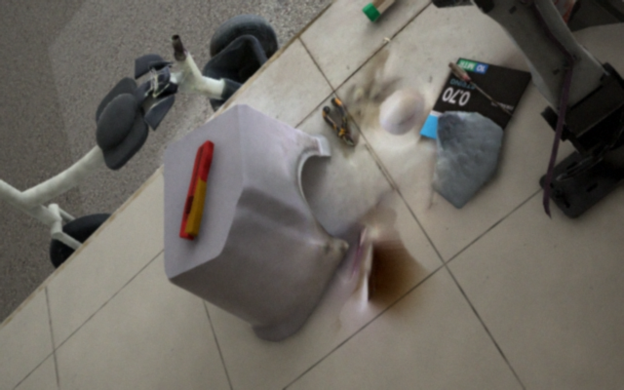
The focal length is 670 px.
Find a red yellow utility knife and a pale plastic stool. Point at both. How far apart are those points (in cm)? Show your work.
Red yellow utility knife: pixel (193, 214), depth ≈ 92.8 cm
Pale plastic stool: pixel (236, 265), depth ≈ 91.4 cm
Gap across the image ≈ 9.3 cm
Depth gap = 92.8 - 91.4 = 1.4 cm
Straight-line distance = √(gap across the image² + depth gap²) = √(9.3² + 1.4²) = 9.4 cm
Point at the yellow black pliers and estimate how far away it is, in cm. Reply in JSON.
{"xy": [342, 136], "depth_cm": 110.0}
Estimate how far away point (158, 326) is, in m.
1.22
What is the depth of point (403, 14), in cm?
113.2
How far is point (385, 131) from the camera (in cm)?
106.2
